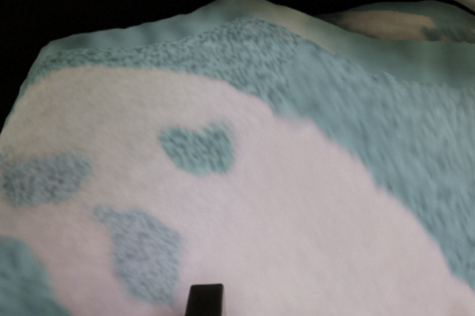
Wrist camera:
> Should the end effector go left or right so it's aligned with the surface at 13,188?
left
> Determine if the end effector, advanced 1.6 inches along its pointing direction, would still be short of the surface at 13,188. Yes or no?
No
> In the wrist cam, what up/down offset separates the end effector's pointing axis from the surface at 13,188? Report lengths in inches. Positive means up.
0.7
